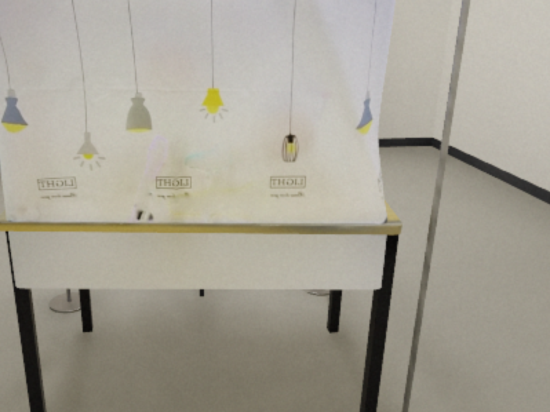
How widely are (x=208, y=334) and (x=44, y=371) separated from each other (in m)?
0.66

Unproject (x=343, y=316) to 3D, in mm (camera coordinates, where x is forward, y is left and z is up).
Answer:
(2586, -306, -498)

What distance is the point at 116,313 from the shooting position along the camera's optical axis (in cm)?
250.7

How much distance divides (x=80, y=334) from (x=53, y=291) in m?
0.43

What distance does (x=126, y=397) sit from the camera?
1.97m

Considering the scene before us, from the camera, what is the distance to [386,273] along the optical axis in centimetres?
165.3

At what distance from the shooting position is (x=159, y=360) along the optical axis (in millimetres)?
2193

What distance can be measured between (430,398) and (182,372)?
0.90 meters

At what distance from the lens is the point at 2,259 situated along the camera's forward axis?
296.6 cm

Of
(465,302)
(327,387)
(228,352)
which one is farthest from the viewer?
(465,302)

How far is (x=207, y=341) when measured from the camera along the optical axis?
2339 millimetres

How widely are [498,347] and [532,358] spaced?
0.13 m

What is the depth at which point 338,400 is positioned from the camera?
203.0cm

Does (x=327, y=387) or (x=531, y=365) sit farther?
(x=531, y=365)

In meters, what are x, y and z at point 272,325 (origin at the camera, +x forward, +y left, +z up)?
(2.477, 0.014, -0.523)

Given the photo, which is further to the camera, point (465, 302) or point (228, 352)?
point (465, 302)

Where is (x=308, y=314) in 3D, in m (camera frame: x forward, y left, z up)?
(2.582, -0.146, -0.493)

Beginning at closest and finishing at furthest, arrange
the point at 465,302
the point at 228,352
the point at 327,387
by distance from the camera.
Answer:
1. the point at 327,387
2. the point at 228,352
3. the point at 465,302

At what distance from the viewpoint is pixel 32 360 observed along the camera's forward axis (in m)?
1.65

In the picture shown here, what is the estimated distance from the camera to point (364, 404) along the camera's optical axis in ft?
5.93

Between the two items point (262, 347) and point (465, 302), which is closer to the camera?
point (262, 347)

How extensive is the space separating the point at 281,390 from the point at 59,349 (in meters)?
0.90

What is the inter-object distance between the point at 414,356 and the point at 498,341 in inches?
38.12
